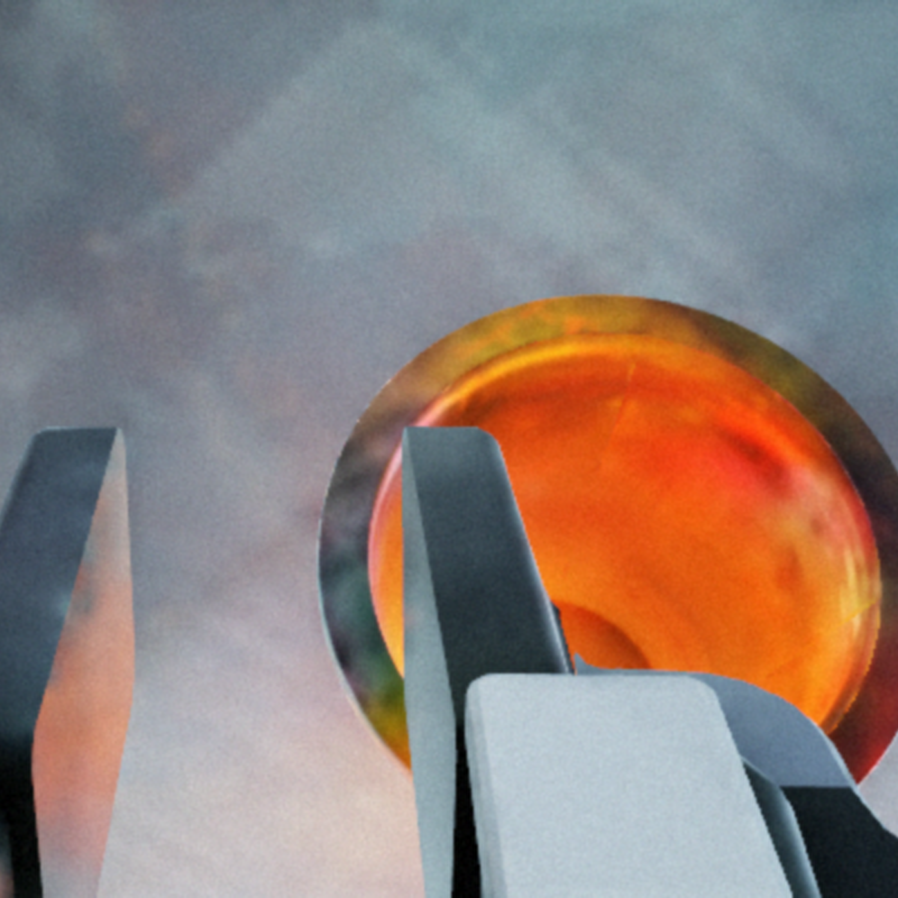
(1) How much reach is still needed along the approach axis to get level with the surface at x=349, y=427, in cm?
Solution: about 8.4 centimetres
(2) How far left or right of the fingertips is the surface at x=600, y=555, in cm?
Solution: right: 3.6 centimetres
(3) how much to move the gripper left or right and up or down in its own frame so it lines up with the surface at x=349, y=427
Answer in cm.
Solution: right: 0.8 centimetres, down: 2.9 centimetres
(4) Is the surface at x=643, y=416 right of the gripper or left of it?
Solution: right
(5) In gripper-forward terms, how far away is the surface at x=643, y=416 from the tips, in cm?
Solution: about 4.0 centimetres
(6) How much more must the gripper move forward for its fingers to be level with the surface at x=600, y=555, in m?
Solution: about 0.056 metres
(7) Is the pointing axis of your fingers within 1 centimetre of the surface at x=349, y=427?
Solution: no
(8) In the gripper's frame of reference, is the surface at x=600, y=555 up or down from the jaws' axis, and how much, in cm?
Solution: down: 3.2 centimetres
